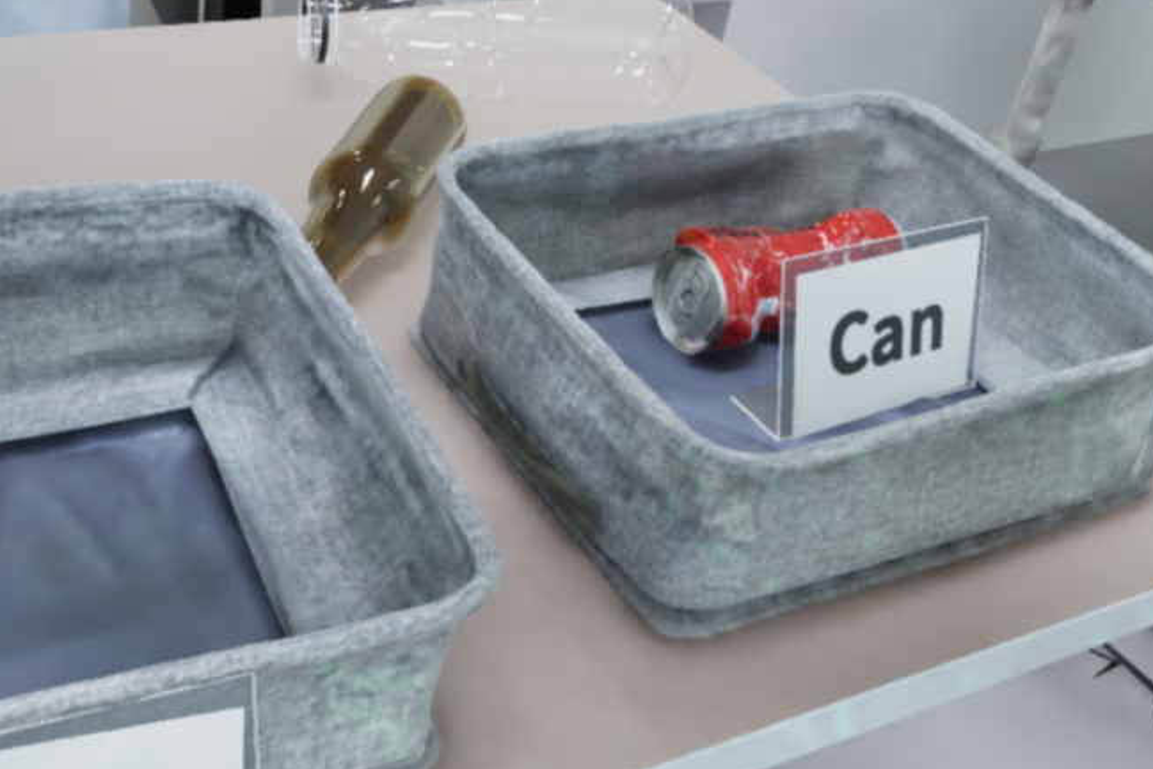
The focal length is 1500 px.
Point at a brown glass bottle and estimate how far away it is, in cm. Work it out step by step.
Pixel: (389, 180)
Opposite edges: (337, 142), (421, 211)
Span in pixels = √((421 − 337)² + (211 − 142)²) = 109 px
Real span ≈ 5.2 cm
Distance from the camera = focal length × real span ÷ span in pixels = 1500 × 5.2 ÷ 109 = 71.6 cm
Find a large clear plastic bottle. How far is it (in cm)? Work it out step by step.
Pixel: (519, 11)
Opposite edges: (298, 19), (692, 44)
Span in pixels = √((692 − 298)² + (44 − 19)²) = 395 px
Real span ≈ 22.4 cm
Distance from the camera = focal length × real span ÷ span in pixels = 1500 × 22.4 ÷ 395 = 85.1 cm
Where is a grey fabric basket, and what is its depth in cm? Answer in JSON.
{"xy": [739, 530], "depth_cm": 53.3}
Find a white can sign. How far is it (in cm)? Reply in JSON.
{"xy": [926, 318], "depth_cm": 66.9}
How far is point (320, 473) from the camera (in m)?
0.56
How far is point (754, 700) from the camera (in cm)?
53.2
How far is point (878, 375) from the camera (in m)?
0.66
